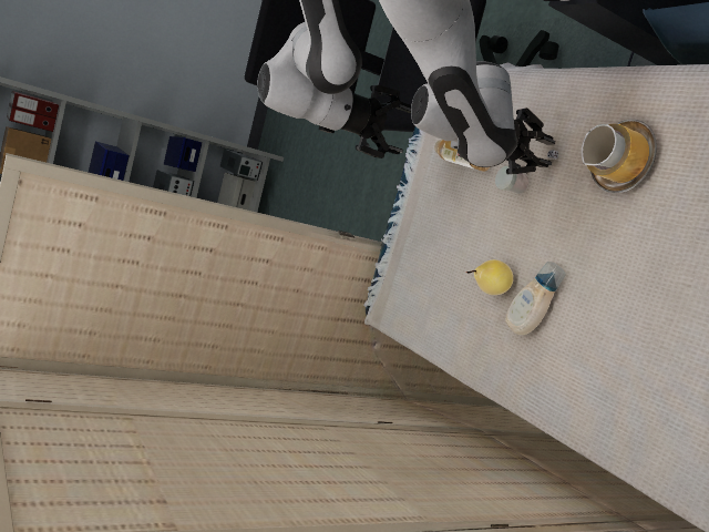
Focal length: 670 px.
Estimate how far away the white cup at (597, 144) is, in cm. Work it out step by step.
Real span ≈ 7.5 cm
Opposite edges: (582, 143), (624, 147)
Span in the image = √((624 - 582)² + (147 - 143)²) = 42 px
Distance = focal length × real span / span in the image = 670 × 7.5 / 42 = 119.6 cm
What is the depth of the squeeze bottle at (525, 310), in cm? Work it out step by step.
Real span ≈ 11.9 cm
Opposite edges: (512, 330), (546, 283)
Span in the image = √((546 - 512)² + (330 - 283)²) = 58 px
Distance = focal length × real span / span in the image = 670 × 11.9 / 58 = 137.5 cm
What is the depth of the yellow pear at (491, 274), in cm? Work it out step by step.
Real span ≈ 7.9 cm
Opposite edges: (482, 263), (507, 291)
Span in the image = √((507 - 482)² + (291 - 263)²) = 38 px
Distance = focal length × real span / span in the image = 670 × 7.9 / 38 = 139.3 cm
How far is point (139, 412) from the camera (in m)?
1.212
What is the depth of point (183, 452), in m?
1.089
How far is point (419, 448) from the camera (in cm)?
141.0
